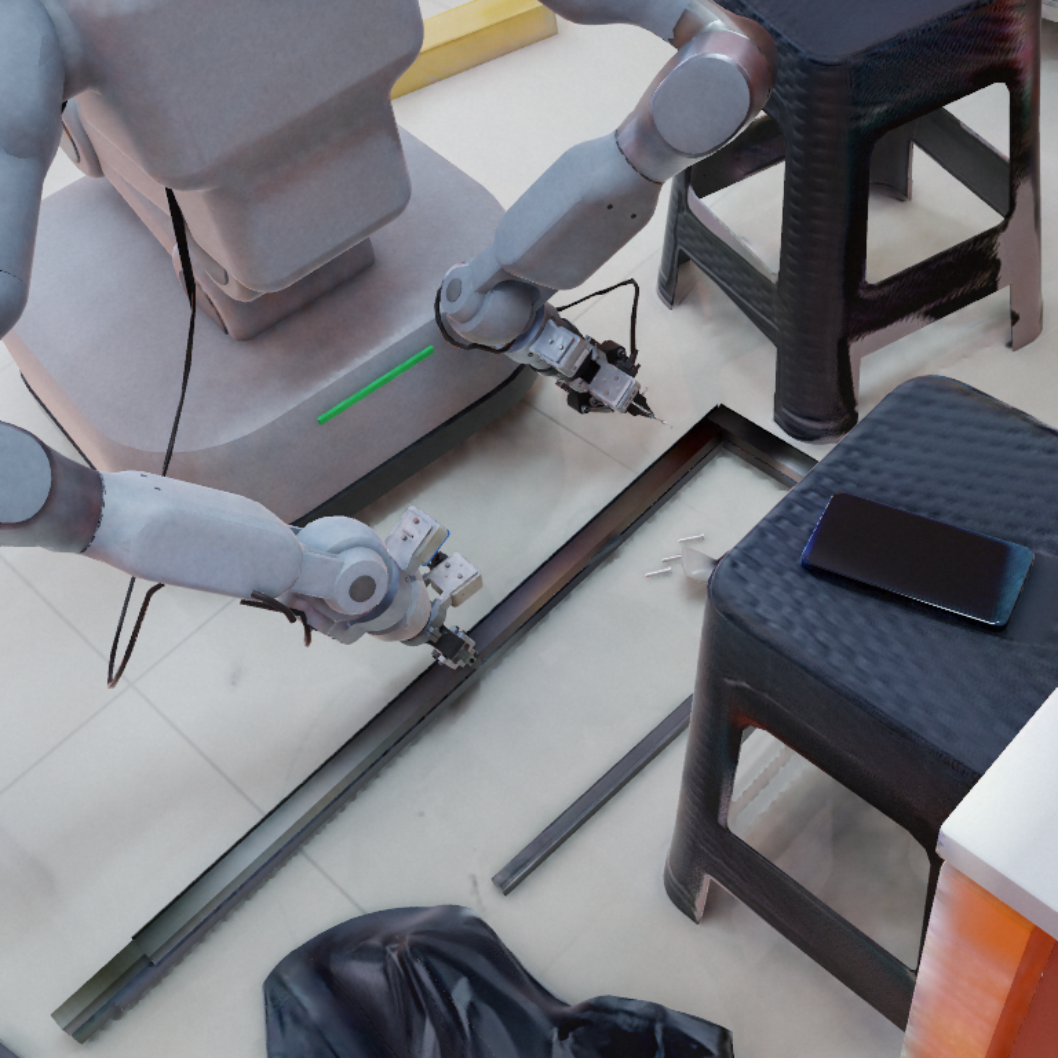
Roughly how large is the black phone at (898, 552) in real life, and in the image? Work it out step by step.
True size ≈ 14.4 cm
Edges: (817, 526), (1020, 593)
Apparent size = sqrt((1020 - 817)^2 + (593 - 526)^2) = 214 px
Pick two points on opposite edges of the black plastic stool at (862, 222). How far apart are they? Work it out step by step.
True size ≈ 45.1 cm
Edges: (665, 222), (1041, 222)
Apparent size = 1041 - 665 = 376 px
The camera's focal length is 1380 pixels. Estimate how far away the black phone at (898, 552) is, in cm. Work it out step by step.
Distance = focal length * true size / apparent size = 1380 * 14.4 / 214 = 92.9 cm
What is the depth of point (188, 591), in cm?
169.7
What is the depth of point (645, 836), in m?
1.413
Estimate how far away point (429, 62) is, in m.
2.255
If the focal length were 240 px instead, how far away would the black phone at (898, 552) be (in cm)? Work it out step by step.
Distance = focal length * true size / apparent size = 240 * 14.4 / 214 = 16.1 cm
